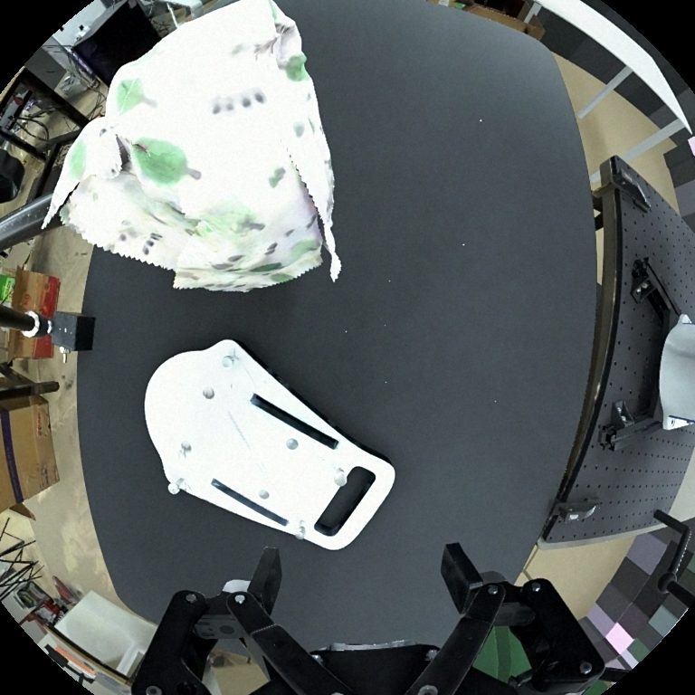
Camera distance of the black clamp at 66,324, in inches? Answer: Roughly 10.1in.
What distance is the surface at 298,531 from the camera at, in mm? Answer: That's 256mm.
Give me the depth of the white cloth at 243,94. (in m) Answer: Roughly 0.052m.
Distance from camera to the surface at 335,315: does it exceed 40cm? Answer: No
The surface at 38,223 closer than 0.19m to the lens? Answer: Yes
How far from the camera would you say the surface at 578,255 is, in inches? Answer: Approximately 11.5in.
